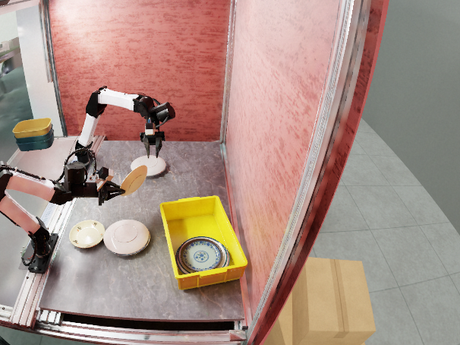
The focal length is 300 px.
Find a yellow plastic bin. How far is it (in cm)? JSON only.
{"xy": [202, 217], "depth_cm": 123.7}
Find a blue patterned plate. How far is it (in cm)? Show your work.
Pixel: (190, 255)
Endpoints: (180, 255), (222, 255)
Size in pixels = 222 − 180 = 42 px
True size ≈ 15.2 cm
Distance from the camera = focal length × true size / size in pixels = 300 × 15.2 / 42 = 108.6 cm
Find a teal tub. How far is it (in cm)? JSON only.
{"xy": [21, 146], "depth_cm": 153.5}
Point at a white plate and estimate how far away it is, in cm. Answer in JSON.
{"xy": [118, 232], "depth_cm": 109.2}
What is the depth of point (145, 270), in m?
1.01
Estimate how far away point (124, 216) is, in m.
1.22
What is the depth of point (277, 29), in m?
0.66
